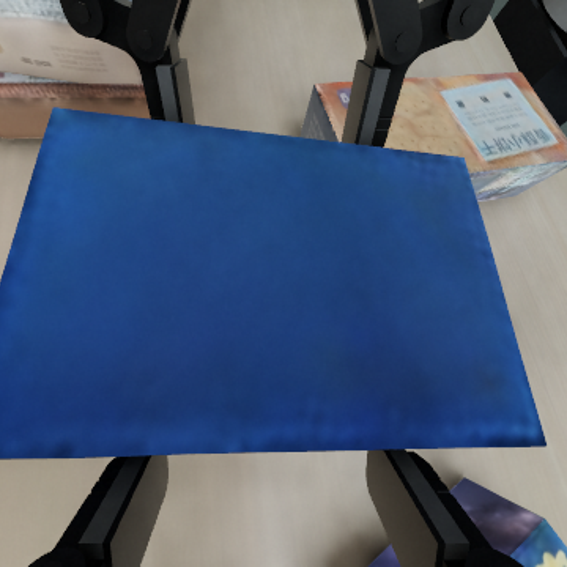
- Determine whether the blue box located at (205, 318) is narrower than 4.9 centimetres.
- No
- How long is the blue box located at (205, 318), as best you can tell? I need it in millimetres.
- 155 millimetres
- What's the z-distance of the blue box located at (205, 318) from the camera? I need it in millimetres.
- 86 millimetres
